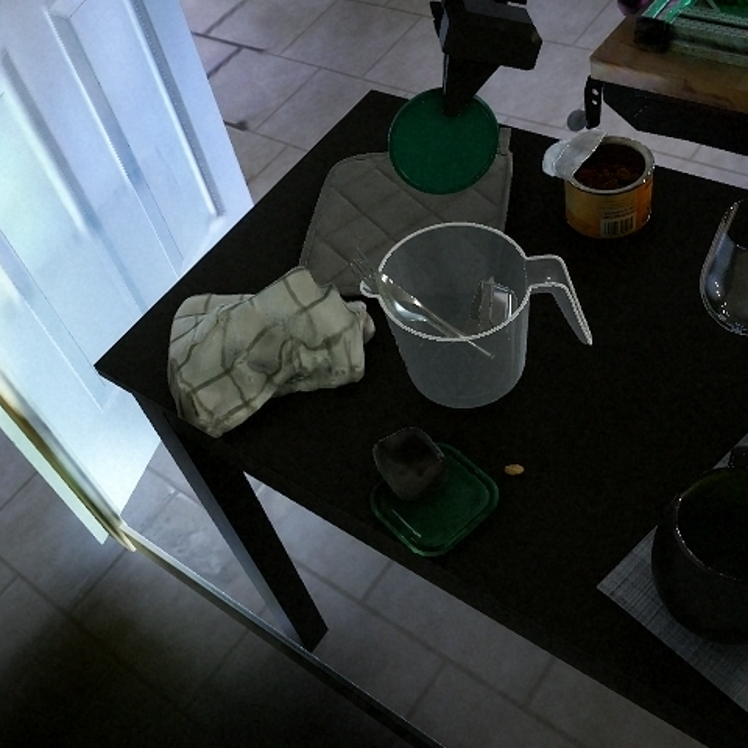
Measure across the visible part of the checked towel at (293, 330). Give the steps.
Actual span ≈ 20.6 cm
Opposite edges: (168, 381), (364, 302)
Span in the image = √((364 - 168)² + (381 - 302)²) = 211 px
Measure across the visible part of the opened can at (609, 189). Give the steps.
Actual span ≈ 10.5 cm
Opposite edges: (609, 135), (609, 239)
Span in the image = 239 - 135 = 104 px
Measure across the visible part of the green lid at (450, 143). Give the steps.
Actual span ≈ 8.8 cm
Opposite edges: (389, 130), (496, 154)
Span in the image = √((496 - 389)² + (154 - 130)²) = 110 px
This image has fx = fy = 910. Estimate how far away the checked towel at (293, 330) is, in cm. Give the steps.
Depth = focal length · actual span / span in the image = 910 · 20.6 / 211 = 88.8 cm
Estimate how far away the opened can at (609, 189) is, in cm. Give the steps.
Depth = focal length · actual span / span in the image = 910 · 10.5 / 104 = 91.9 cm
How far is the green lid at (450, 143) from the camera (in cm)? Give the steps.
Depth = focal length · actual span / span in the image = 910 · 8.8 / 110 = 72.8 cm
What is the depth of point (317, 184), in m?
1.055
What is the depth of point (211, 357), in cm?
85.7
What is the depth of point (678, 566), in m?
0.584
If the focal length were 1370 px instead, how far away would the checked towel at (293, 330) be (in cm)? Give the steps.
Depth = focal length · actual span / span in the image = 1370 · 20.6 / 211 = 133.8 cm
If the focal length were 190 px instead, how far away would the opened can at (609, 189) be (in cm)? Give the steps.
Depth = focal length · actual span / span in the image = 190 · 10.5 / 104 = 19.2 cm
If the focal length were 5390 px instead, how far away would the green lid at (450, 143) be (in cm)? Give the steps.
Depth = focal length · actual span / span in the image = 5390 · 8.8 / 110 = 431.2 cm
